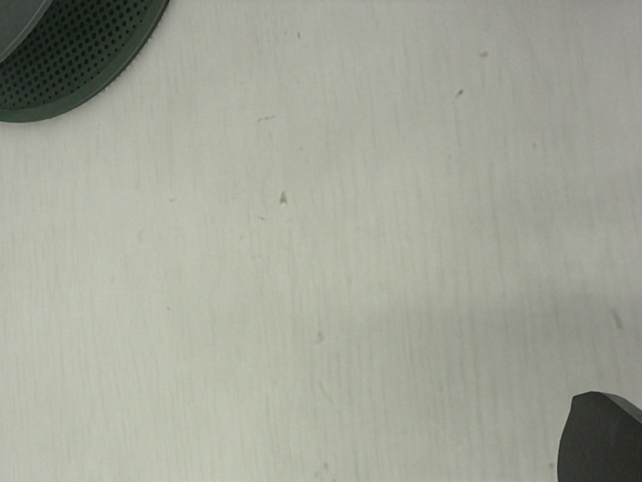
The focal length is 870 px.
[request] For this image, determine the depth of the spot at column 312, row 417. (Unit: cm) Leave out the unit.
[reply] 36.0
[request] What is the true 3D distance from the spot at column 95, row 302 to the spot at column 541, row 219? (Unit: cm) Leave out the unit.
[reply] 21.4
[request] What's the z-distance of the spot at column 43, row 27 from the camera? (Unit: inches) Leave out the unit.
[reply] 17.1
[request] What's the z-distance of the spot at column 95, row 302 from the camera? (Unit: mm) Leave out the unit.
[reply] 415
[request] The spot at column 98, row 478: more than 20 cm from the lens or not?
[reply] yes
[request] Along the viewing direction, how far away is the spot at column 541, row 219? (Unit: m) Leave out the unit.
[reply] 0.322
